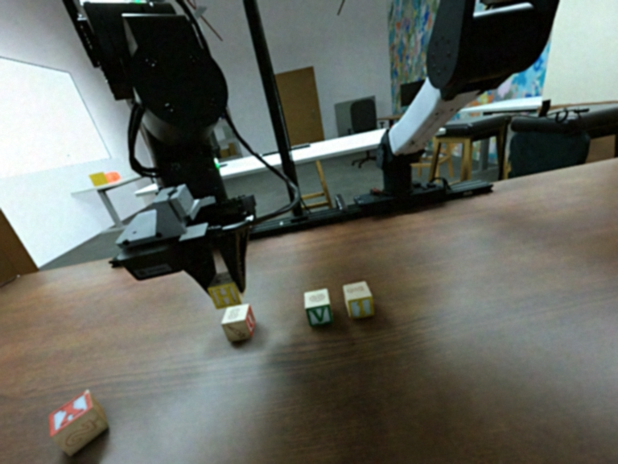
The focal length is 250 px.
How far off is the spot at pixel column 173, row 262 from the spot at pixel column 300, row 242, in cm? Round it.
Answer:
about 36 cm
How far does the camera sit from the spot at pixel column 179, row 217, in cm? Round it.
Answer:
about 17 cm
I'd like to know the distance between the spot at pixel column 528, row 437 and the spot at pixel column 103, row 287. Report lengths in cm. Round it.
Answer:
about 67 cm
